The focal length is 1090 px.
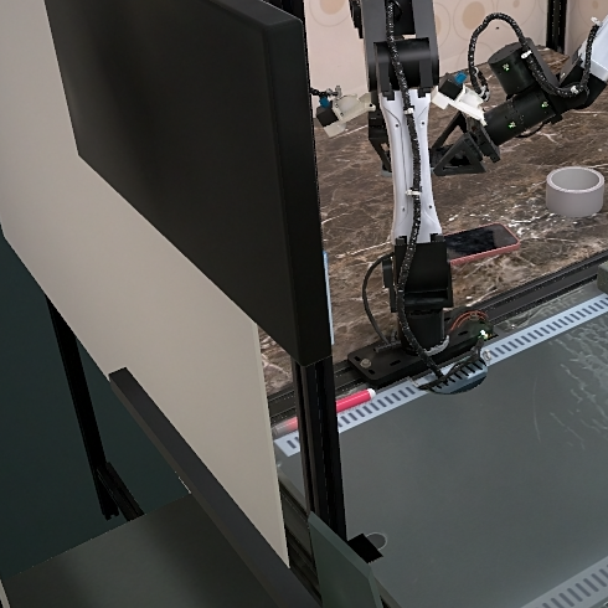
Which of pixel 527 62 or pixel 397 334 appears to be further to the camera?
pixel 527 62

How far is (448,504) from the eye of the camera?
1.22 meters

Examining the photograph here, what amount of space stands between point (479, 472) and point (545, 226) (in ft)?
1.91

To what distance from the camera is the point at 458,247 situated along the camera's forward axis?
1.66 meters

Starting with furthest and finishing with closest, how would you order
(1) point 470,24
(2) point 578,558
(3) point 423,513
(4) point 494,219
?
1. (1) point 470,24
2. (4) point 494,219
3. (3) point 423,513
4. (2) point 578,558

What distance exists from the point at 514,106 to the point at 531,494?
2.270ft

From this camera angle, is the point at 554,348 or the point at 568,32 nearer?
the point at 554,348

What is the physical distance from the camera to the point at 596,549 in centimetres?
114.7

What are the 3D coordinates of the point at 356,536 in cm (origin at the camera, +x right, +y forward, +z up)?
(6.1, 125.4, -26.7)

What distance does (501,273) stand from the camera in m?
1.61

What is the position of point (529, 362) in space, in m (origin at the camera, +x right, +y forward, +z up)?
(0.295, 1.419, -0.077)

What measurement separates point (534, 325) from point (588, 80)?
39.6cm

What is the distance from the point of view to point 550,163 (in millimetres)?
1887

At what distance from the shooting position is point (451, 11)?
2238 millimetres

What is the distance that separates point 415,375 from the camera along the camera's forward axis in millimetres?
1439

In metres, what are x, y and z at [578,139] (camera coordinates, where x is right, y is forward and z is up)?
(0.497, 1.953, 0.297)

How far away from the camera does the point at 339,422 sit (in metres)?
1.35

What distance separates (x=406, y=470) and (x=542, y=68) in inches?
27.56

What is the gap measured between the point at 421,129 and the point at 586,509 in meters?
0.51

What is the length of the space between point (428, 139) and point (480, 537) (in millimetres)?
1002

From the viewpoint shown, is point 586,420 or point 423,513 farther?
point 586,420

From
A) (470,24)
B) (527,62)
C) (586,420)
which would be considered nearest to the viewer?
(586,420)

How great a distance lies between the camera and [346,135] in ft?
6.72
